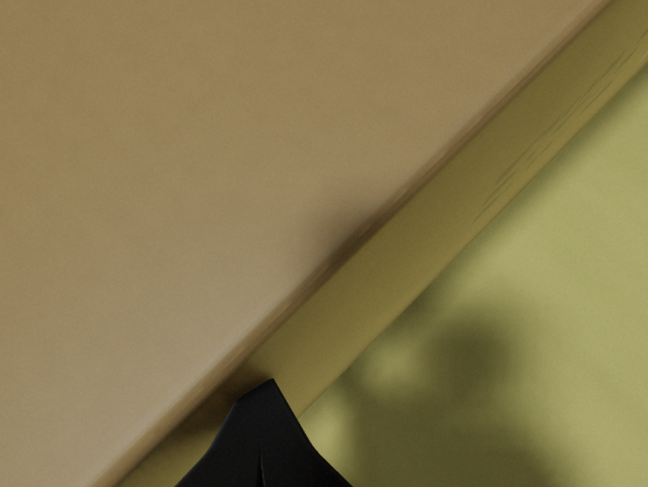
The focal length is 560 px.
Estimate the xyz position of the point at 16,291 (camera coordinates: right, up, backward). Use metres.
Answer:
(-0.047, -0.007, -0.083)

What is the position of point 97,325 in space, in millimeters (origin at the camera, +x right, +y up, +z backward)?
(-33, -12, -81)

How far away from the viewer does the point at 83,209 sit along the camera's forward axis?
0.087m

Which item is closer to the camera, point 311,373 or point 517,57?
point 517,57

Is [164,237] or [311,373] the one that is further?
[311,373]

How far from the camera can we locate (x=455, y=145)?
0.088 m

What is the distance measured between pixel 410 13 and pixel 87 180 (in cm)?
6.0

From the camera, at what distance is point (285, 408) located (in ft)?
0.305

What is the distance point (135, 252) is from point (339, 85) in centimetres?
4.2

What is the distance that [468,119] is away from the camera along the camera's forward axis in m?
0.088

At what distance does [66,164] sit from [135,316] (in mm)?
29

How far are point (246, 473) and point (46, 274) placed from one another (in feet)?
0.140

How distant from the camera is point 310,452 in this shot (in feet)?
0.255

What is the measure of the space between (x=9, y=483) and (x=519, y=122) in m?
0.106

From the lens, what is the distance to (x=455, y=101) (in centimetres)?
8.9

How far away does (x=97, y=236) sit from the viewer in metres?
0.085

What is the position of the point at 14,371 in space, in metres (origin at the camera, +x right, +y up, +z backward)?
(-0.045, -0.019, -0.080)

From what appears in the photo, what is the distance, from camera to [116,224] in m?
0.086

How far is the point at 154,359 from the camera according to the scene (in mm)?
79
